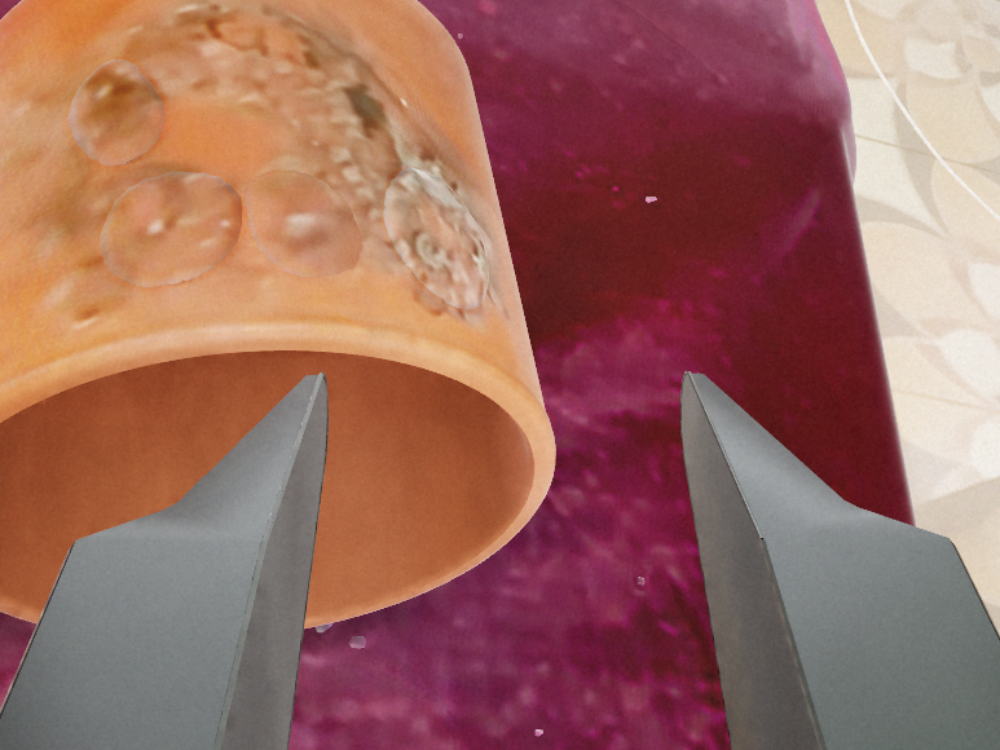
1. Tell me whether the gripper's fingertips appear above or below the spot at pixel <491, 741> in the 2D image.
Above
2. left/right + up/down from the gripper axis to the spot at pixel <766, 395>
Right by 3.1 inches, down by 5.9 inches
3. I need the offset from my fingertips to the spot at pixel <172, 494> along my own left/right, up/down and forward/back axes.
Left by 2.8 inches, down by 4.9 inches, forward by 6.5 inches
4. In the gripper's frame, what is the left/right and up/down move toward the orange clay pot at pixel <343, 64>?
Left by 1.1 inches, down by 0.7 inches
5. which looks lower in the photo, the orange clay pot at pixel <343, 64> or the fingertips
The fingertips
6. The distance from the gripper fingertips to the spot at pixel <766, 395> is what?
11.9 inches
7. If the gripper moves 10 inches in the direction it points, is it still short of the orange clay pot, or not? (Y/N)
N
